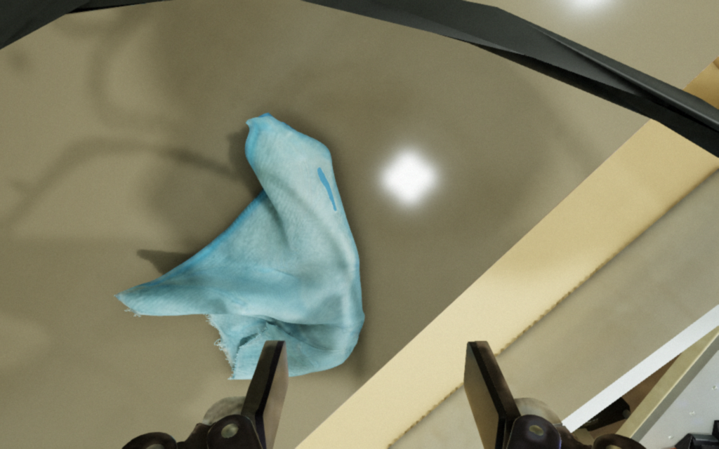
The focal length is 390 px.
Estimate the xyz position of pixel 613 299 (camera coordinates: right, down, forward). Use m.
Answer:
(0.272, 0.080, 0.421)

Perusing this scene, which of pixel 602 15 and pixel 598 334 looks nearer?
pixel 602 15

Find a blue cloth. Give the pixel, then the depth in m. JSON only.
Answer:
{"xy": [281, 241], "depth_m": 0.250}

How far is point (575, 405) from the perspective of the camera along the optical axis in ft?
1.240

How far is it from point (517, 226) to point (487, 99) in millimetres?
86

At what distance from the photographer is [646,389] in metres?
1.426

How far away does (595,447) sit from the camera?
0.331ft

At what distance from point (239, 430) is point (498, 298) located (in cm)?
42.4

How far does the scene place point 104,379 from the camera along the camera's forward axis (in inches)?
12.21

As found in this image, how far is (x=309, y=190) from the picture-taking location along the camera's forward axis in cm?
23.0

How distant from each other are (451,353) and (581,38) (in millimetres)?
391

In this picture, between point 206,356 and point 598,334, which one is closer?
point 206,356

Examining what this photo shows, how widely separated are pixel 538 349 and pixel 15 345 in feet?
1.637

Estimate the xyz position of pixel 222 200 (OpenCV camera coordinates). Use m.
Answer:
(-0.091, -0.016, 0.260)

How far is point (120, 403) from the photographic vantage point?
0.318 metres

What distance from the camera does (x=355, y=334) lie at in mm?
281

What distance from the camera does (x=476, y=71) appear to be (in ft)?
0.762

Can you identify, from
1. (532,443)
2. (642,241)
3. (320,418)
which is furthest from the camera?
(642,241)
